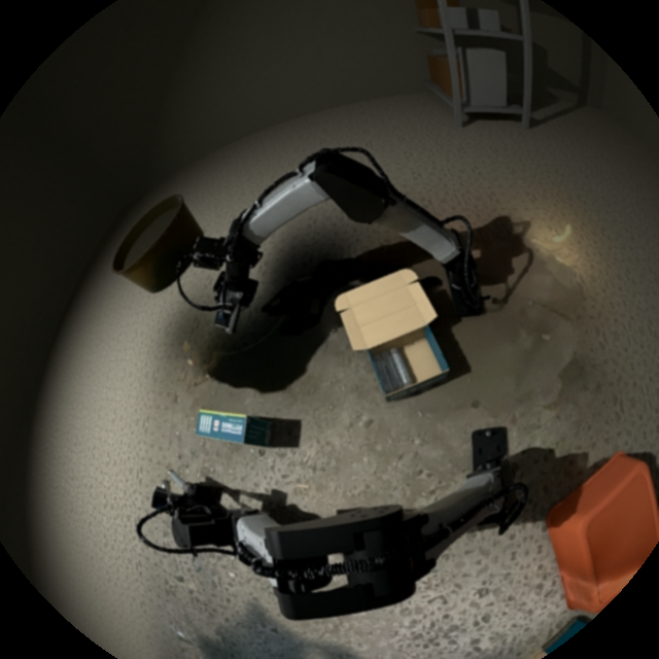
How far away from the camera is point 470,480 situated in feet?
1.036

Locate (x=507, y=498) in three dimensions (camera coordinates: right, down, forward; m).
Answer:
(0.255, 0.243, 0.274)

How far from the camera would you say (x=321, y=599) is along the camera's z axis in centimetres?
13.9

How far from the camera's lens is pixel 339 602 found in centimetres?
13.8

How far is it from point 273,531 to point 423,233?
19.47 inches

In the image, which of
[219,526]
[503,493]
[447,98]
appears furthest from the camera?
[447,98]

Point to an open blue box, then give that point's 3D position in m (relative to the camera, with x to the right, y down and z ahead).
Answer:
(394,323), at (0.139, -0.012, 0.562)

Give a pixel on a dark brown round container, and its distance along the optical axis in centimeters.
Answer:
[151,239], 99.1 centimeters

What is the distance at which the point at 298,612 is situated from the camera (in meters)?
0.131

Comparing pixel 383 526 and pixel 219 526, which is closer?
pixel 383 526

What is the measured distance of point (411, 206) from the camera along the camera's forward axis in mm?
433

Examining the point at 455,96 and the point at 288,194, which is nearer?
the point at 288,194

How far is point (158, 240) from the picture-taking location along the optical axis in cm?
83.4

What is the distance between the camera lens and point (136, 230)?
106.2 cm

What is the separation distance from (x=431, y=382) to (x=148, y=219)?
56.22 inches

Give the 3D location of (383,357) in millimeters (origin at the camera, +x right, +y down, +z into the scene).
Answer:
(119, 62, 583)

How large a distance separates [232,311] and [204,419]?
0.258 m

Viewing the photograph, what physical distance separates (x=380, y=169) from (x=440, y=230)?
170mm

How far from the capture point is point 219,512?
0.376 m

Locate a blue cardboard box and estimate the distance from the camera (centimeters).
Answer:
(229, 427), 51.5 centimeters
